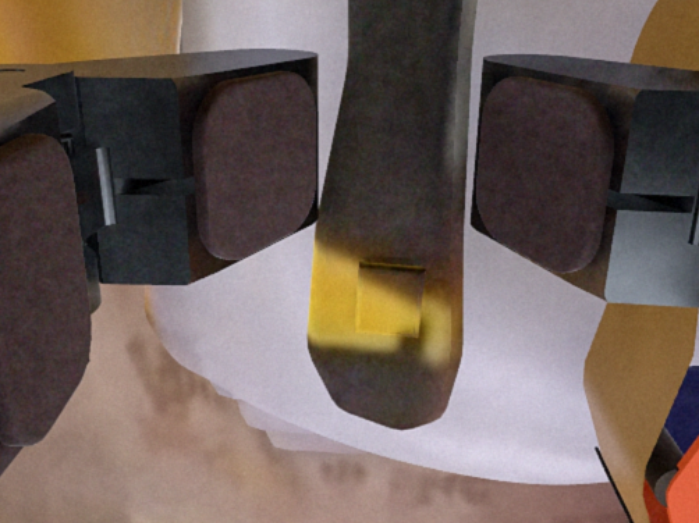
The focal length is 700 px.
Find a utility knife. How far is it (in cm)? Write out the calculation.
Position in the image: (426, 6)
Edge pixels: (328, 160), (466, 168)
Apparent span = sqrt((466 - 328)^2 + (168 - 160)^2) = 138 px
True span: about 2.8 cm
Depth = focal length * true span / apparent span = 700 * 2.8 / 138 = 14.2 cm
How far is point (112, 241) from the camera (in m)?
0.11
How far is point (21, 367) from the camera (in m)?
0.07
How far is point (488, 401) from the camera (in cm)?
21.2
